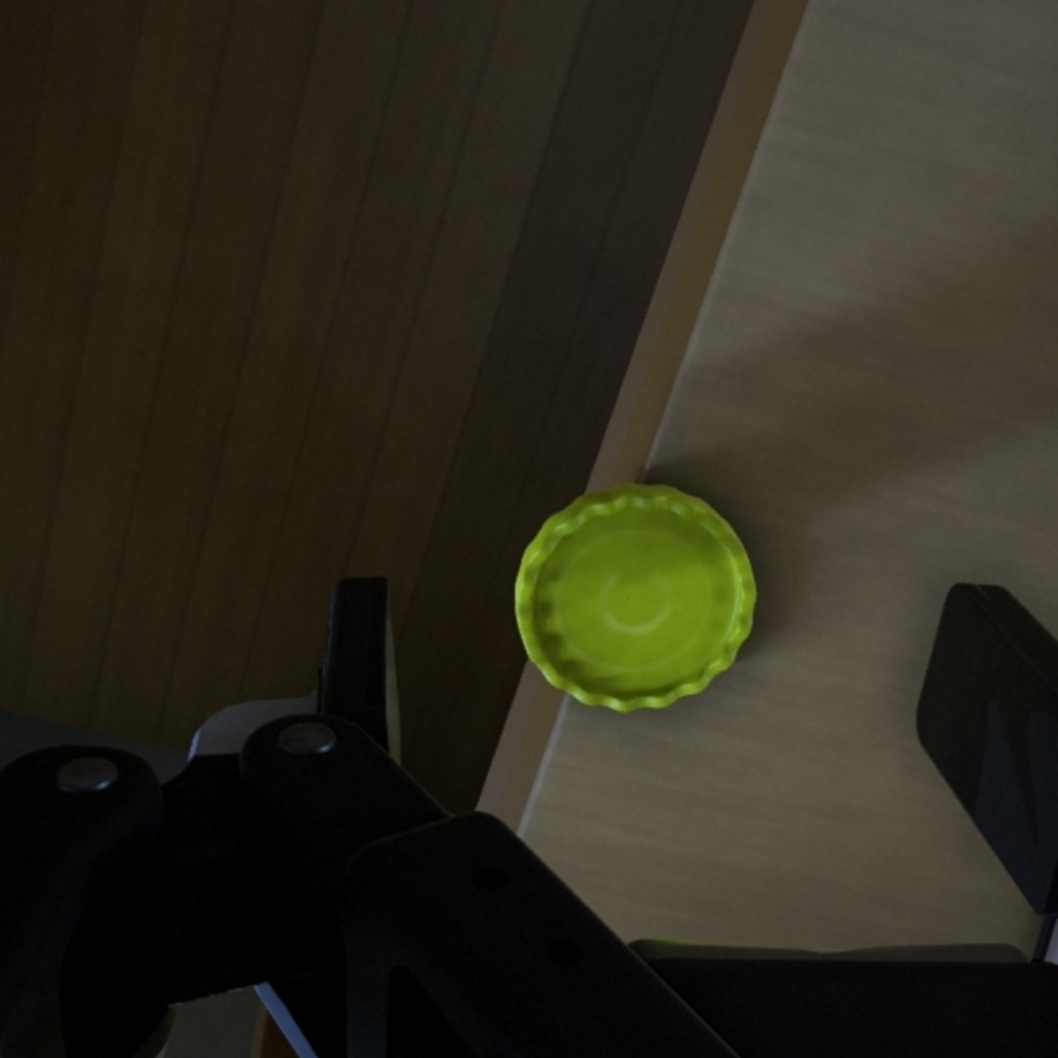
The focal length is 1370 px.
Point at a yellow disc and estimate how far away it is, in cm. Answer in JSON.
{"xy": [627, 614], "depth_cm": 18.6}
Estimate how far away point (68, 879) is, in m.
0.10
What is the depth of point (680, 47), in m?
0.85
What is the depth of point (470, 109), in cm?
86.6
